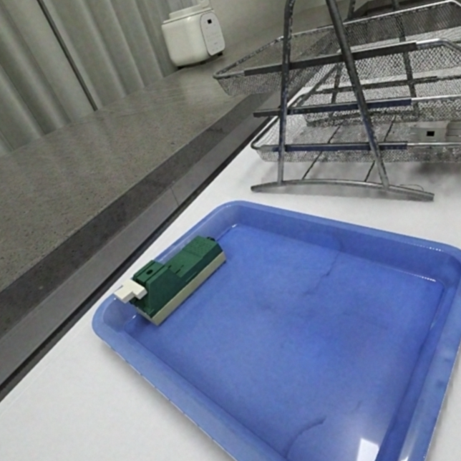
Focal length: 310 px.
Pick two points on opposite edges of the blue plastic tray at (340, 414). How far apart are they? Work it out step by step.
Real size ≈ 32.2 cm
Edge pixels: (108, 296), (443, 398)
Apparent size = √((443 - 108)² + (398 - 296)²) = 350 px
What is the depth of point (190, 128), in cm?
59.4
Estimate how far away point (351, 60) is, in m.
0.345
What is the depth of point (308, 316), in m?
0.306
